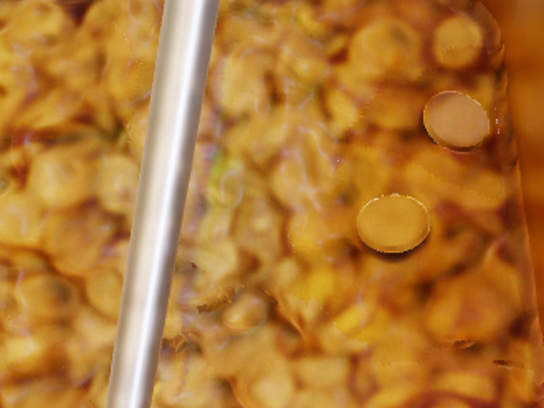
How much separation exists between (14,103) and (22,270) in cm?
7.1

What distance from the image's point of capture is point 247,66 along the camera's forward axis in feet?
1.588

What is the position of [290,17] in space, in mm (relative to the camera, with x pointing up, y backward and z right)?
(80, -505, 8)

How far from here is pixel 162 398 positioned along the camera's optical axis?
1.469 ft

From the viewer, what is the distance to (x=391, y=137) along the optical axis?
47.5cm

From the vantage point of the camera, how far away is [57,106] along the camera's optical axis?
0.475m

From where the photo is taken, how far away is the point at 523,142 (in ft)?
1.502

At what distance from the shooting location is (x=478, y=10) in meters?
0.501

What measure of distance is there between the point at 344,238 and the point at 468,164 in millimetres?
60

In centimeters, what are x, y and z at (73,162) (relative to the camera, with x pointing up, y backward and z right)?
(1.6, -46.3, -7.9)

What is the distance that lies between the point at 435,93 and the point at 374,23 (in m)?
0.039

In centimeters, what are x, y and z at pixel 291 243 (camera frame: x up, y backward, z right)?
(-1.5, -44.8, 0.8)

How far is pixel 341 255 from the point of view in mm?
452

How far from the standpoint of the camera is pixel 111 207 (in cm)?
46.7

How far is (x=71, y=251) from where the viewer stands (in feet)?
1.503
